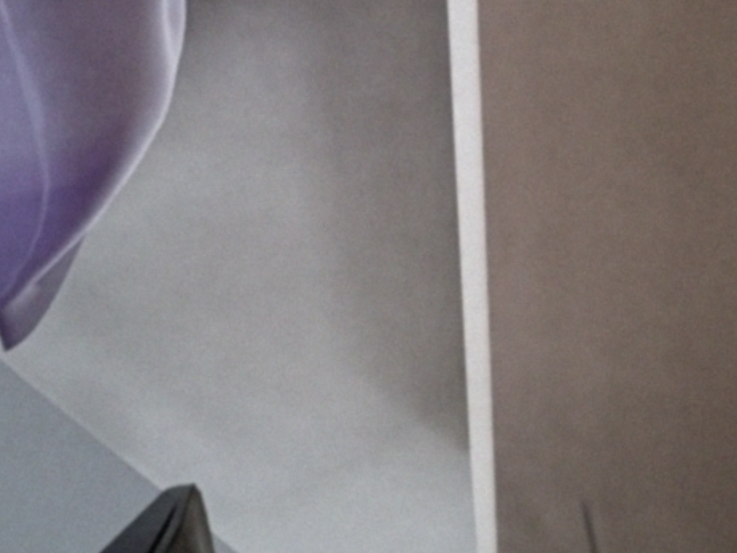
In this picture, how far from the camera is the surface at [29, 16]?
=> 4 in
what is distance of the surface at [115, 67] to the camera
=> 5 in
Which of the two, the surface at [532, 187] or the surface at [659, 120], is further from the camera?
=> the surface at [532, 187]
